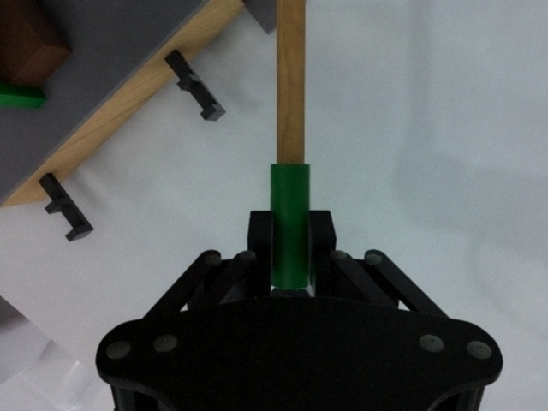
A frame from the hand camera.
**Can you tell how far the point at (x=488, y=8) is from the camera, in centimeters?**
25.8 centimeters

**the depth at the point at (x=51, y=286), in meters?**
0.340 meters

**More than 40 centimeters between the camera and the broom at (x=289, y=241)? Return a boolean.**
false

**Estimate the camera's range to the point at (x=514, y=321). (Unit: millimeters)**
273 millimeters

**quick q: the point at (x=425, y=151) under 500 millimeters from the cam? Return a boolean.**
true

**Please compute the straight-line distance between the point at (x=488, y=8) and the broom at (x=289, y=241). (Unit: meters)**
0.172 meters

